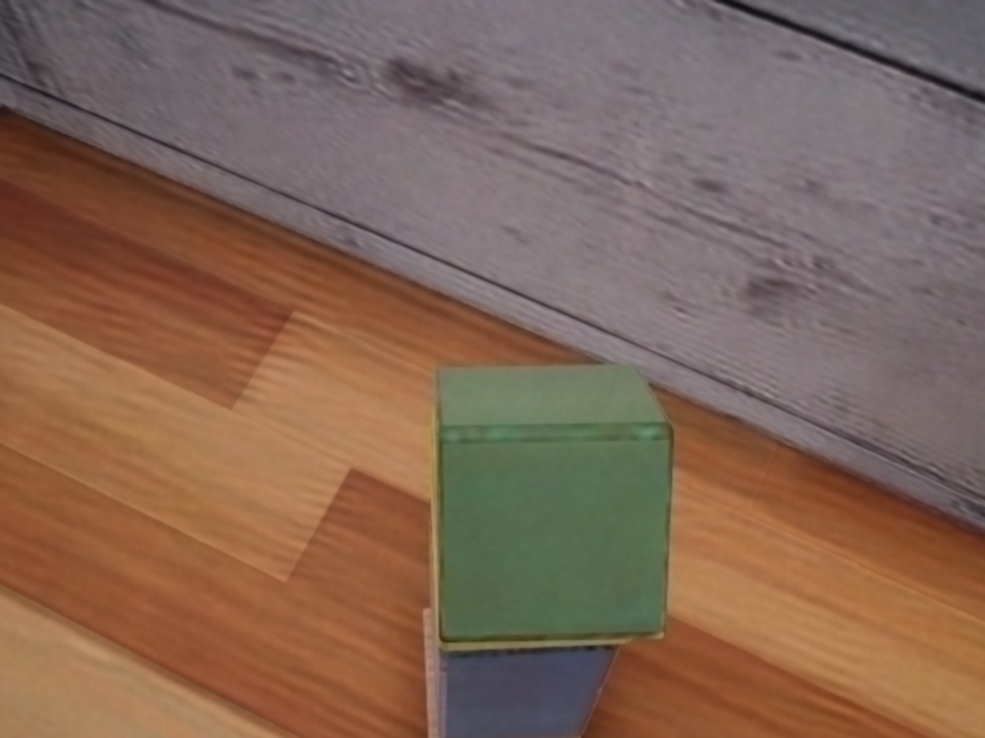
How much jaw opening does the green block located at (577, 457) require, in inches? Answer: approx. 1.1in
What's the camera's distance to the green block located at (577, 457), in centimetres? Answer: approx. 15.7cm
